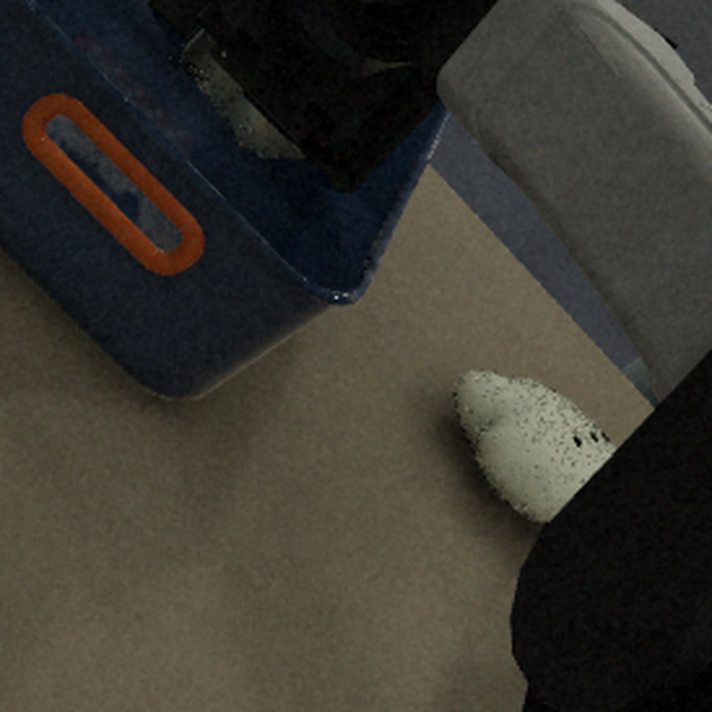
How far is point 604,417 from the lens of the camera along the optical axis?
1.217m

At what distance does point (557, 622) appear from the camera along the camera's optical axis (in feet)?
1.870

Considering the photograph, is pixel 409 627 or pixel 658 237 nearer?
pixel 658 237

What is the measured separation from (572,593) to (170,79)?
1.826 feet

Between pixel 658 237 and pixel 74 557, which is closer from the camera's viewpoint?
pixel 658 237

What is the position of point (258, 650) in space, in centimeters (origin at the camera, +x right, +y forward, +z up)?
(-3.8, 88.4, -11.4)

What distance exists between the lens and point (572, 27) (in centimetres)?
68.4

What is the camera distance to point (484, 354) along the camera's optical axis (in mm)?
1158

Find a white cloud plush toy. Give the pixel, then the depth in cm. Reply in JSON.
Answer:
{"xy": [513, 443], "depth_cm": 105.2}

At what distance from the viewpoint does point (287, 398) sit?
39.38 inches

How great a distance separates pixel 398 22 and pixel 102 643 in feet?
0.809

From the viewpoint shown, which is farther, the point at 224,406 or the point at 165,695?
the point at 224,406

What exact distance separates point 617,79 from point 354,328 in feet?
1.390

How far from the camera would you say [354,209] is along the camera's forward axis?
1.015 metres

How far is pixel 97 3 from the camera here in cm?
106.5

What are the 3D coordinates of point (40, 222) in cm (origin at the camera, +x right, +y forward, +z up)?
(-12.2, 88.9, 5.2)

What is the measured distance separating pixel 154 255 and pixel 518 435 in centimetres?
24.3

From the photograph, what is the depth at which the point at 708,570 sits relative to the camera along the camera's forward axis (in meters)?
0.541
